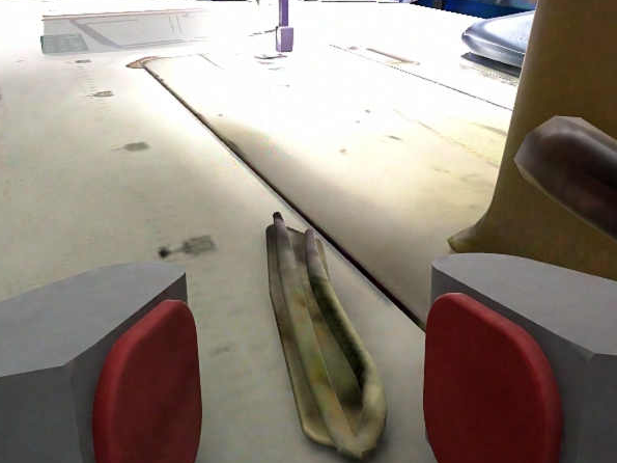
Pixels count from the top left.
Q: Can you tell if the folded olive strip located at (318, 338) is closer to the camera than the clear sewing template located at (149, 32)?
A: yes
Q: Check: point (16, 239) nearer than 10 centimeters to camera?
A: no
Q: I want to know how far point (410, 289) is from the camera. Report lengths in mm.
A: 155
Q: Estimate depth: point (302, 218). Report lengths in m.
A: 0.191
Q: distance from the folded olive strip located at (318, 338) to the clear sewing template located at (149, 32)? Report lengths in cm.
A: 44.1
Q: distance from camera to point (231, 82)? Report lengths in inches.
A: 13.9
